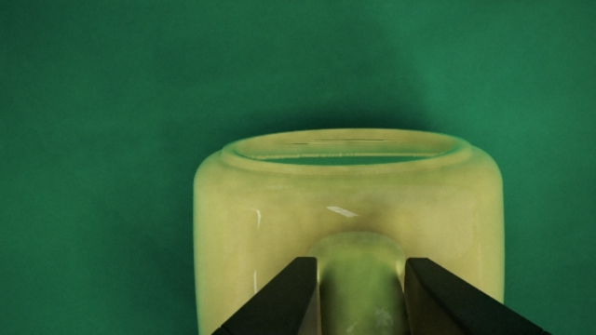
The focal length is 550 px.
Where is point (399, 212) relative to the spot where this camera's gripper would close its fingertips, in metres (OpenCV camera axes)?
(0.011, -0.013, 0.007)

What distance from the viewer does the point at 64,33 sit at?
0.19m

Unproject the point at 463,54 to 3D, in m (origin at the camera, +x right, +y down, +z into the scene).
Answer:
(0.056, -0.039, 0.186)

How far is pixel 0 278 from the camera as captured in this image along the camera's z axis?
219mm

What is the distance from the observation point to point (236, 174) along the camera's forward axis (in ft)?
0.43

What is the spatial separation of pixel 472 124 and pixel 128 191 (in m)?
0.13

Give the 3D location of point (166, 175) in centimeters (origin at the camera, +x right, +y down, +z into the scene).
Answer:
(-4.9, 0.3, 20.5)

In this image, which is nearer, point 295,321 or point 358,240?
point 295,321

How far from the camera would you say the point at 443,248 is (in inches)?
4.73

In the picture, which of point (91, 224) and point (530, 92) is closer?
point (530, 92)

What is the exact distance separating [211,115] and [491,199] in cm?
10.5

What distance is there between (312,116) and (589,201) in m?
0.11

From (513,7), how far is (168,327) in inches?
6.84

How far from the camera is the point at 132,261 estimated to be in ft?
0.70

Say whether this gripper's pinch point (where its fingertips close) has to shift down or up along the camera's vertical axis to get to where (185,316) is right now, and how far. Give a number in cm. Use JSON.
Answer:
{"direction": "down", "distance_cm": 3.6}

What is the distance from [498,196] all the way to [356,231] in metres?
0.04

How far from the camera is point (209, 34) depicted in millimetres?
190

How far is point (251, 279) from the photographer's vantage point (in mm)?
125

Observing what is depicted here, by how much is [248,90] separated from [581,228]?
0.443 feet

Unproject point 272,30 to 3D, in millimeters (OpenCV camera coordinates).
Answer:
(-9, -47, 189)

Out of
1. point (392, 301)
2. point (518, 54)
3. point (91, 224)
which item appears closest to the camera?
point (392, 301)

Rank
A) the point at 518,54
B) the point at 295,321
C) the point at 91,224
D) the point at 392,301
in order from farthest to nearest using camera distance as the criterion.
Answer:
the point at 91,224, the point at 518,54, the point at 392,301, the point at 295,321

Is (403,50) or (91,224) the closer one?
(403,50)

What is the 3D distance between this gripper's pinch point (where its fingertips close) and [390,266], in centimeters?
0.8

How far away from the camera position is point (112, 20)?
189 millimetres

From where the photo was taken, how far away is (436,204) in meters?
0.12

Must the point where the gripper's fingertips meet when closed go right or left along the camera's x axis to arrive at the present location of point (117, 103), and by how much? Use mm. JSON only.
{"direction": "left", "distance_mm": 76}
